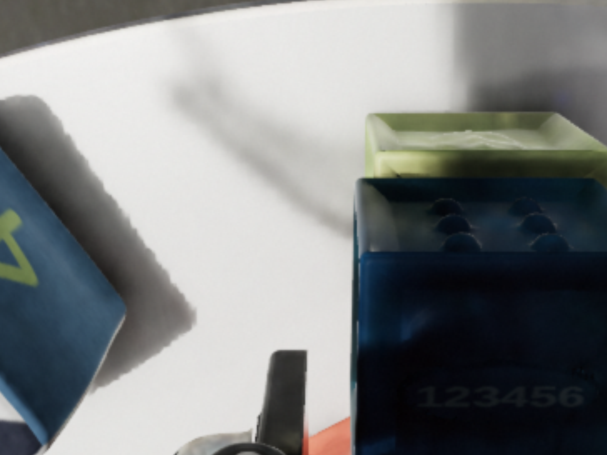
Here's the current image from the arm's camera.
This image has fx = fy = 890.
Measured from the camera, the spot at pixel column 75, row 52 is 10 in away.
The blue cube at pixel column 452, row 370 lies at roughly 6 in from the camera.
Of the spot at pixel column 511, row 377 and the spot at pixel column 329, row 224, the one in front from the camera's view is the spot at pixel column 511, row 377.
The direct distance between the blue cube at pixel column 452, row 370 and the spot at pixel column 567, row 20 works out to 5 in.
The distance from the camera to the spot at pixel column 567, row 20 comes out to 9 in.
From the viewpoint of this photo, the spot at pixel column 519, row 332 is 6 in away.
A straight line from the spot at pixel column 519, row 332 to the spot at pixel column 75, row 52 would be 6 in long.
